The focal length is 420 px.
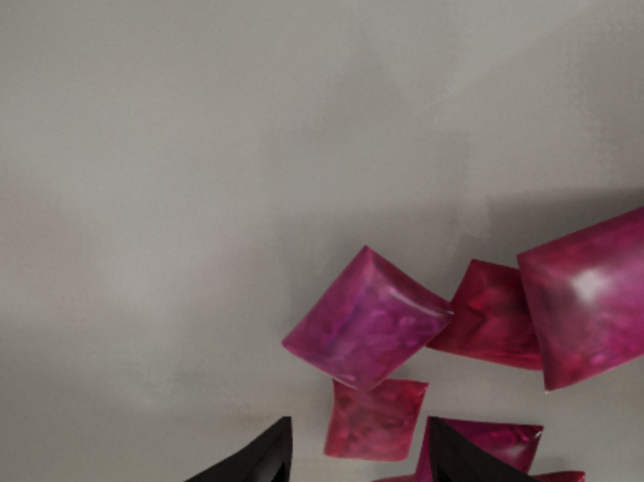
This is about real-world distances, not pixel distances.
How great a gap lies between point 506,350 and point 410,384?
0.035 metres

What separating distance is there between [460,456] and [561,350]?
0.126 ft

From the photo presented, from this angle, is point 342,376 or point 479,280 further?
point 342,376

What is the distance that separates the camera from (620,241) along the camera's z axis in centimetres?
9.7

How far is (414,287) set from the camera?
11.7cm

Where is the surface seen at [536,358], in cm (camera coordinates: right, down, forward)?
(6.6, 3.6, 12.5)

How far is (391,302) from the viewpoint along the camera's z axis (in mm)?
115

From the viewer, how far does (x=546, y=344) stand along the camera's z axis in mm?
107

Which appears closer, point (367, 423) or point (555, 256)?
point (555, 256)

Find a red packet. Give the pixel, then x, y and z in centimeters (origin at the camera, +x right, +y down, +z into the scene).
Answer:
[386, 438], at (2.4, 7.2, 15.0)

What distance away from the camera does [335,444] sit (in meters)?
0.156

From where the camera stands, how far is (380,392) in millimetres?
141

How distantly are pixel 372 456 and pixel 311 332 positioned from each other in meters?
0.068

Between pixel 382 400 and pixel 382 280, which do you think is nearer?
pixel 382 280

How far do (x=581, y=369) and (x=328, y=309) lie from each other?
0.233 ft

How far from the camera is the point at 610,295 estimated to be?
10.0cm

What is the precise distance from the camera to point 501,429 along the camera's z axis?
0.510ft

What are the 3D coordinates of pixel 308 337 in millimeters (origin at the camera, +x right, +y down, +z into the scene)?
(-4, 29, 126)
